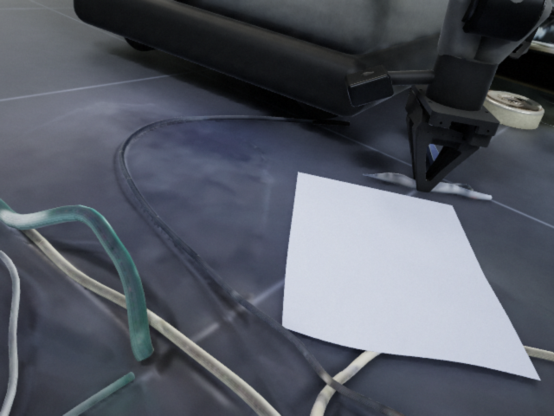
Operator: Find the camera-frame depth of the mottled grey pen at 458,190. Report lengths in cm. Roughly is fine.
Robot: Estimated at 55 cm.
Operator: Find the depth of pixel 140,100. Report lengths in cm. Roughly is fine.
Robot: Estimated at 64 cm.
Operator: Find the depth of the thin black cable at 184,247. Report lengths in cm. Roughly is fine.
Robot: Estimated at 37 cm.
